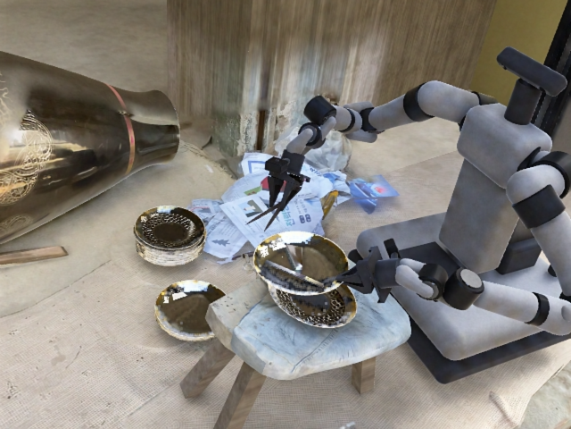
1. In terms of distance to the camera, which is greater: the wooden stool at x=191, y=386 or the hammered plate at x=180, y=225?
The hammered plate
2. dist the wooden bar at x=55, y=250 to the wooden stool at x=191, y=386?
0.66 metres
3. Which is the more distant of the wooden bar at x=55, y=250 and the point at x=310, y=164?
The point at x=310, y=164
4. Which is nearest the camera out of the point at x=284, y=276 and the point at x=103, y=180?
The point at x=284, y=276
